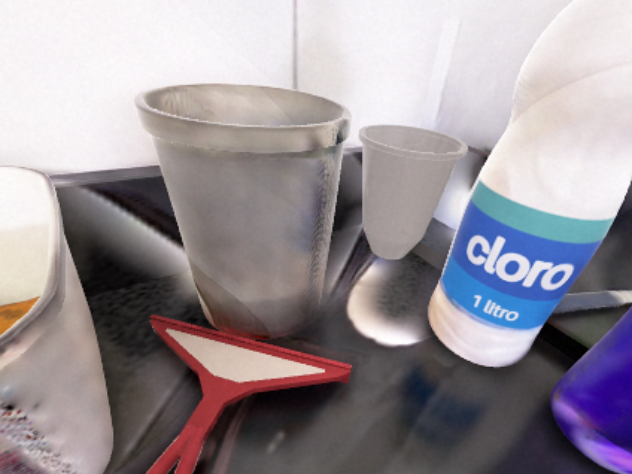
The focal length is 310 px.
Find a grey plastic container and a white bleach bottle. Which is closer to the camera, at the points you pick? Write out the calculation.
Grey plastic container: at (398, 185), depth ~ 26.4 cm
White bleach bottle: at (613, 57), depth ~ 12.3 cm
Depths: 12.3 < 26.4
Closer to the camera: white bleach bottle
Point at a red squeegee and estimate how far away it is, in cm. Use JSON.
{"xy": [264, 370], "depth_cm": 19.1}
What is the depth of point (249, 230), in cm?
16.6
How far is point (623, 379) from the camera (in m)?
0.16
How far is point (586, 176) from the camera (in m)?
0.15
